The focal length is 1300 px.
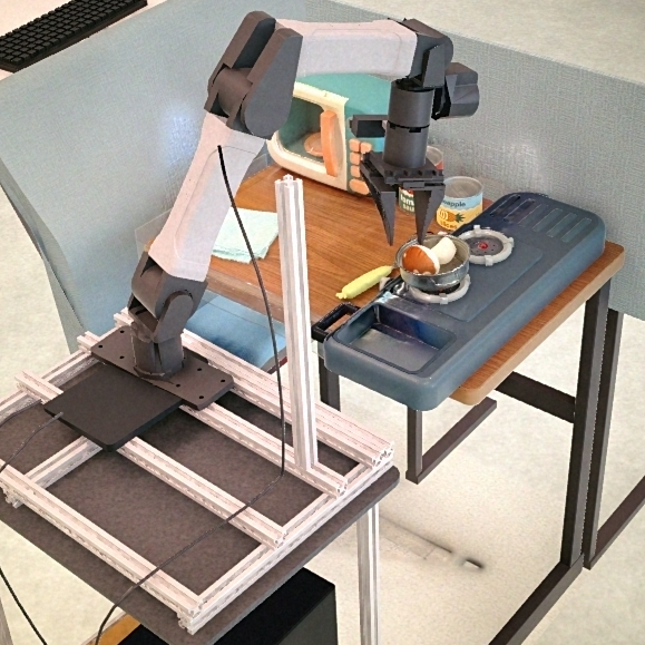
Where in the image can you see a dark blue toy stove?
(519, 252)

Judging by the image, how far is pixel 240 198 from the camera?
6.655 feet

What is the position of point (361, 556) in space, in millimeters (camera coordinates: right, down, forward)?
(49, 293, 1632)

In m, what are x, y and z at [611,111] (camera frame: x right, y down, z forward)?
(0.395, -0.288, 1.788)

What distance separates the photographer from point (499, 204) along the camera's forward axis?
6.232ft

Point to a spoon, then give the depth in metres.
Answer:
[360,287], 1.797 metres

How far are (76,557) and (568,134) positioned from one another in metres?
0.905

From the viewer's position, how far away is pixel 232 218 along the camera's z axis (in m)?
1.964

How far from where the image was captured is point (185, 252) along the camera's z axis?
157.6 cm

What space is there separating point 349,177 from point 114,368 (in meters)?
0.532

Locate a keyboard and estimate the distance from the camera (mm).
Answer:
(97, 16), 2503 mm

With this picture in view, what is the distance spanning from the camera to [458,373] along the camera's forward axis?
162.0 centimetres

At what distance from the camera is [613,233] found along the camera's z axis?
1.887 meters

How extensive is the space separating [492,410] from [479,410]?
1.44 inches

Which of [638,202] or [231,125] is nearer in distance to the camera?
[231,125]

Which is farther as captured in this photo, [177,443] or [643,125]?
[643,125]

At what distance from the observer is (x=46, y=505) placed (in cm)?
148.9

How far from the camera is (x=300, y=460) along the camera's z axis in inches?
60.06

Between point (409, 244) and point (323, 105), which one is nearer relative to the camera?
point (409, 244)

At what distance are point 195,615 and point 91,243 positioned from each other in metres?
0.751
